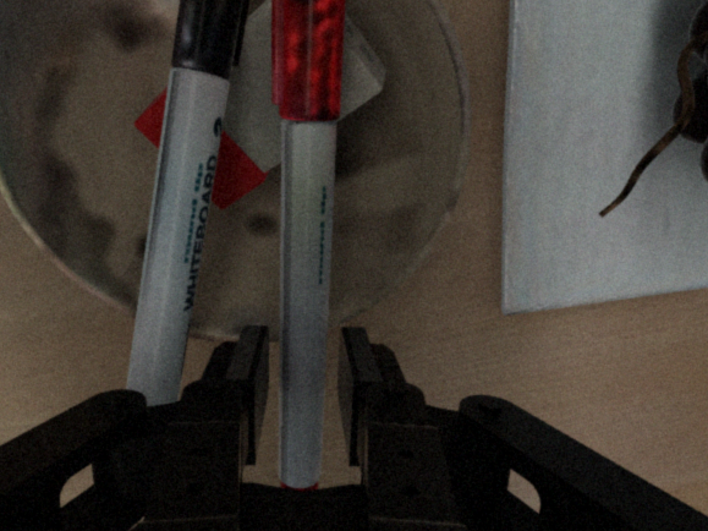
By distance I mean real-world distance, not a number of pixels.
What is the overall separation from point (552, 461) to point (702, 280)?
172mm

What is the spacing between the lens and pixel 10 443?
9.0 cm

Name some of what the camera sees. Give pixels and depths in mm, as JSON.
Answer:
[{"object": "red capped white marker", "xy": [305, 231], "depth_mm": 141}, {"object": "black capped white marker", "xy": [177, 251], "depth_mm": 142}]

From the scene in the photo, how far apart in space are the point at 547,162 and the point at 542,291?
0.056 meters

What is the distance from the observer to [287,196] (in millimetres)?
140

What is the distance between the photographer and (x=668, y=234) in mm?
217

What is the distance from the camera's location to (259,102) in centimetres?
15.7

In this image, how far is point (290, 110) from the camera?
0.434 feet

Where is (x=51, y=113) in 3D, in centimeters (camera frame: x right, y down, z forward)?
(-8.3, -4.2, 15.0)

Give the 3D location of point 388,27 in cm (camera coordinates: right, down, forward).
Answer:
(0.9, -6.3, 15.3)

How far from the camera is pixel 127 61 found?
0.539 ft

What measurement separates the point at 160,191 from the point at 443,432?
90mm

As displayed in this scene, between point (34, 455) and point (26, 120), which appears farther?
point (26, 120)

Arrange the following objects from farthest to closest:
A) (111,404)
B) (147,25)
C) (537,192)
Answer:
(537,192), (147,25), (111,404)

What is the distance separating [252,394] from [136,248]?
0.248 ft

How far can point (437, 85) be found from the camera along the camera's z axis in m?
0.146

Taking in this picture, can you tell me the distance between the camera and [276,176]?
19.4 centimetres

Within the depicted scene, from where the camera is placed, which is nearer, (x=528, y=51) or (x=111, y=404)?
(x=111, y=404)
